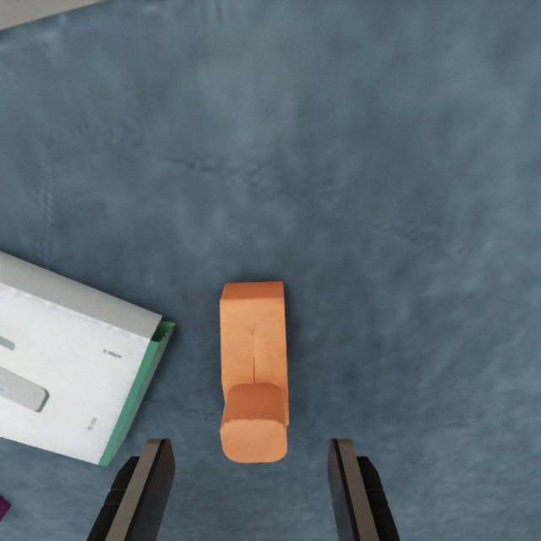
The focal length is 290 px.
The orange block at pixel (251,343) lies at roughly 0.14 metres from the camera.
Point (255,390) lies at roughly 0.13 metres from the camera.
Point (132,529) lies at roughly 0.08 metres from the camera.
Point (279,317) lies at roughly 0.14 metres from the camera.
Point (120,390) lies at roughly 0.16 metres from the camera.
